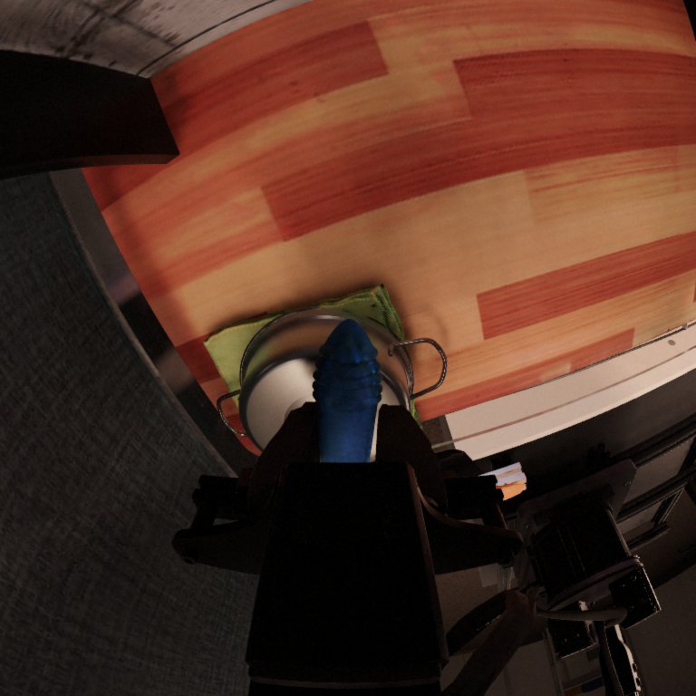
- camera depth of the spot at (619, 103): 12 cm
- camera depth of the green cloth at pixel (224, 342): 18 cm
- camera depth of the spot at (28, 455): 11 cm
- camera depth of the spoon at pixel (354, 386): 12 cm
- camera depth of the spot at (505, 170): 14 cm
- camera depth of the spot at (376, 389): 13 cm
- the spot at (331, 133) distance to camera: 14 cm
- the spot at (20, 380) camera distance: 12 cm
